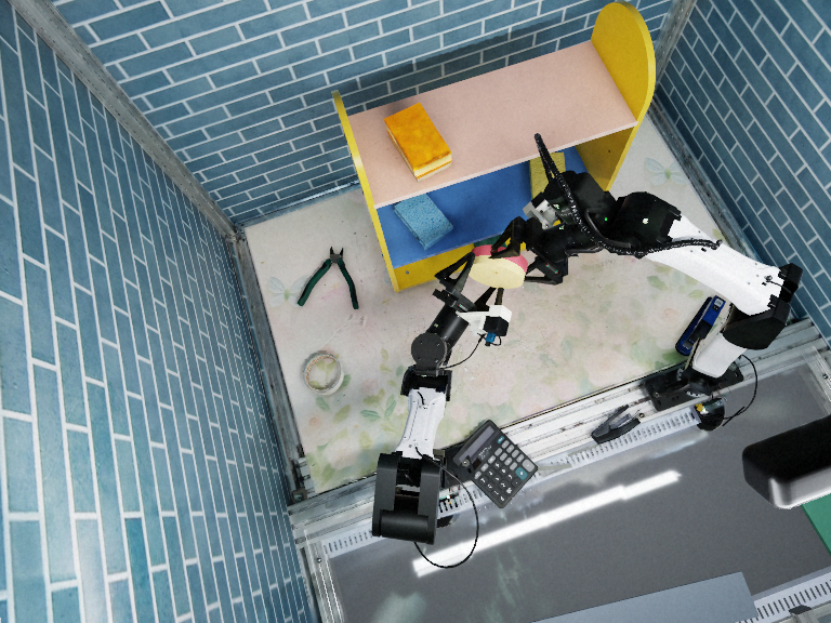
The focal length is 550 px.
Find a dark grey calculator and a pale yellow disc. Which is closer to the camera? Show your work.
Dark grey calculator: at (488, 462), depth ≈ 116.3 cm
Pale yellow disc: at (496, 274), depth ≈ 96.4 cm
Comparison: 96.4 < 116.3
Closer to the camera: pale yellow disc
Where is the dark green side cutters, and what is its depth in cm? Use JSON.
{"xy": [327, 264], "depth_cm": 135.5}
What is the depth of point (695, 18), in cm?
125.6
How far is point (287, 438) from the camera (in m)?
1.287
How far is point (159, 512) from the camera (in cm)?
68.4
